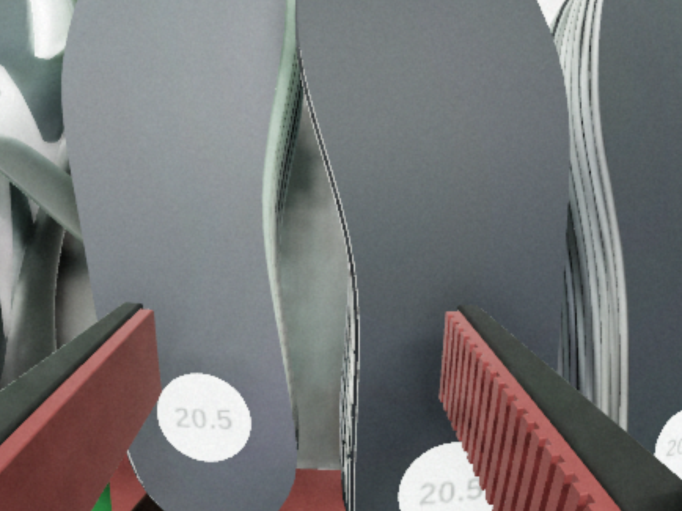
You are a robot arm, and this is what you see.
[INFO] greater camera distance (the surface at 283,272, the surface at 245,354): The surface at 283,272.
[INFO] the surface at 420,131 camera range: 0.131 meters.
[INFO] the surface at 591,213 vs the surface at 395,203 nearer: The surface at 395,203.
